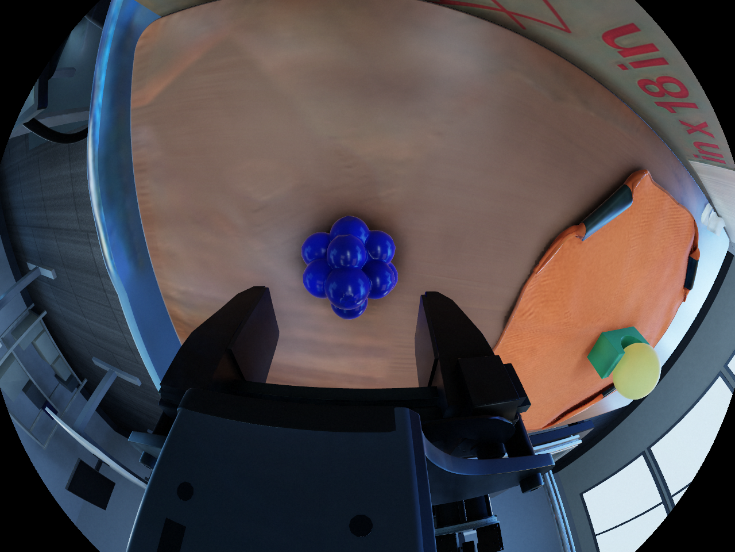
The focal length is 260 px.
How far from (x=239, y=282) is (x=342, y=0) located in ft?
0.505

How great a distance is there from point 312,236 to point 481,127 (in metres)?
0.092

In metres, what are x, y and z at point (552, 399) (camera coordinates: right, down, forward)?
(0.197, 0.131, 0.213)

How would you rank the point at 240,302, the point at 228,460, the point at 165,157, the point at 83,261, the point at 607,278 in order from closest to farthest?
1. the point at 228,460
2. the point at 240,302
3. the point at 165,157
4. the point at 607,278
5. the point at 83,261

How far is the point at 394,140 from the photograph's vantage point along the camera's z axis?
10.4cm

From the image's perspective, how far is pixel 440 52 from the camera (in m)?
0.082

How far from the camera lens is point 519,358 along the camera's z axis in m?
0.172

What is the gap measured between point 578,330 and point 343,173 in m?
0.202

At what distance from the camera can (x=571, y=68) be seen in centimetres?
7.6

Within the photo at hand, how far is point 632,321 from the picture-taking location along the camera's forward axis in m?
0.161

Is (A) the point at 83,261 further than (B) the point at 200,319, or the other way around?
(A) the point at 83,261

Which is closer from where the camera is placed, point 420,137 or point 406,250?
point 420,137

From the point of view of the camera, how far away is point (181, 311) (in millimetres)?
152

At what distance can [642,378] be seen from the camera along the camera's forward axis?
11.5 centimetres

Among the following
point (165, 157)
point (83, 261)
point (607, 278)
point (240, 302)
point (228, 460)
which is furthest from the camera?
point (83, 261)

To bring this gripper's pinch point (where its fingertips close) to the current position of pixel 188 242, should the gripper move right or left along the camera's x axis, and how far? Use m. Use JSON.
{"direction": "left", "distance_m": 0.094}

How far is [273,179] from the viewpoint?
112mm

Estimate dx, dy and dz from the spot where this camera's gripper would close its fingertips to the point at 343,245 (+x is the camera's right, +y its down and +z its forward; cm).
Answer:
(-0.1, -2.5, 0.6)

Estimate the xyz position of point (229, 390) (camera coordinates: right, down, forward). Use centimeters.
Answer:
(-3.5, 2.9, 5.7)

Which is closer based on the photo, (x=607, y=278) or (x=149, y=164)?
(x=149, y=164)

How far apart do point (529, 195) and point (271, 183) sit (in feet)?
0.420

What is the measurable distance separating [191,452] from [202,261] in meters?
0.142

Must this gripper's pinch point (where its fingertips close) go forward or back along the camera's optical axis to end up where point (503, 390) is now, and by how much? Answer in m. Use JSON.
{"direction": "back", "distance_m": 0.049}

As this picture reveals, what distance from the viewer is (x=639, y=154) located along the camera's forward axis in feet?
0.303

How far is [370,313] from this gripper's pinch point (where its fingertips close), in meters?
0.056

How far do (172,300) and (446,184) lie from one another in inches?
7.24

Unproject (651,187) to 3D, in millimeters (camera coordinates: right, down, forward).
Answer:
(197, -61, 99)
